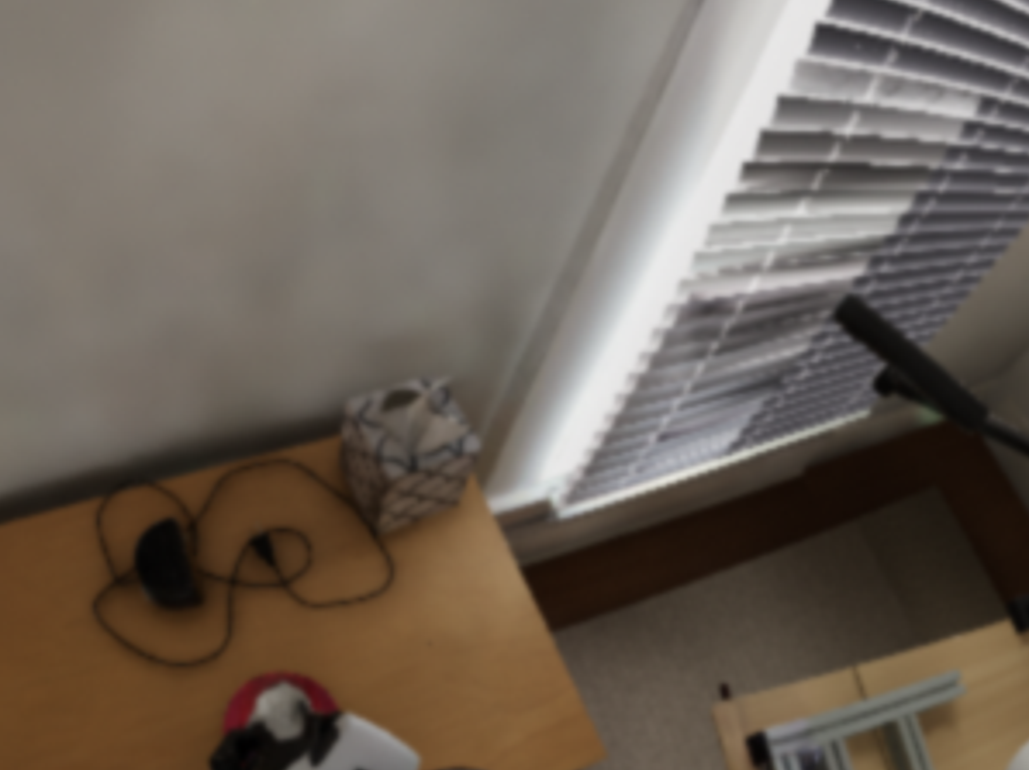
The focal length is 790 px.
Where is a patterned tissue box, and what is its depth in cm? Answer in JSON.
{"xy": [419, 457], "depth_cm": 82.6}
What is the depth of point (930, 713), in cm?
98.9
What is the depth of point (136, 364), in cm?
77.0
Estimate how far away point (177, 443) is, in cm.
92.3
